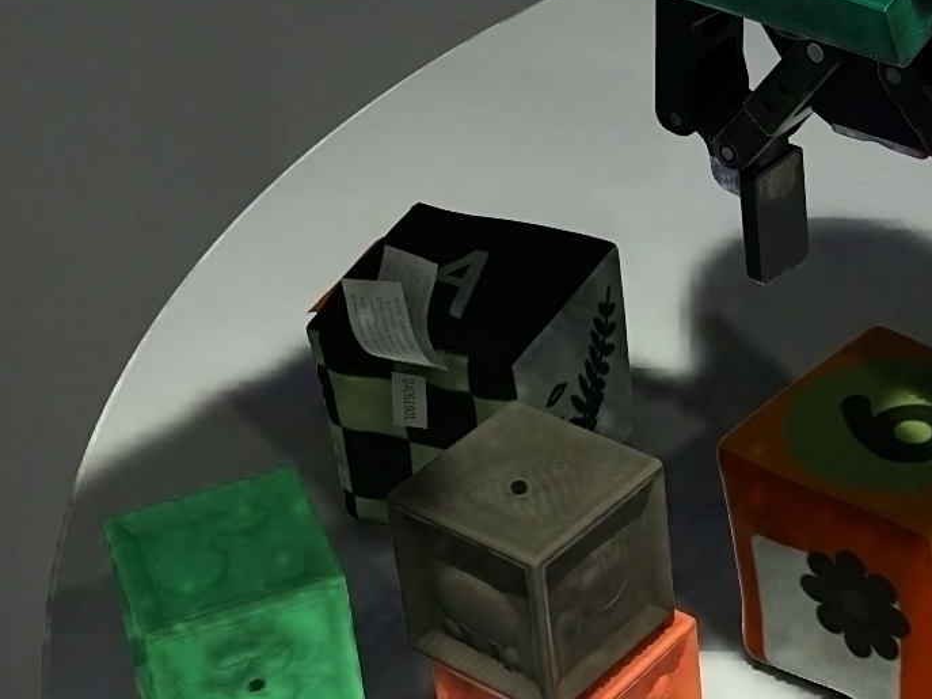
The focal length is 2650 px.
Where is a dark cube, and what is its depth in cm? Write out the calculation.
Position in the image: (518, 498)
Edge pixels: (394, 561), (668, 539)
Apparent size = sqrt((668 - 394)**2 + (561 - 539)**2) = 275 px
Physical size ~ 7.5 cm
Distance = focal length * physical size / apparent size = 2650 * 7.5 / 275 = 72.3 cm
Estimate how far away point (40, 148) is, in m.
1.37
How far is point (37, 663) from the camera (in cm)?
150.3
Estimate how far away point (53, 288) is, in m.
1.41
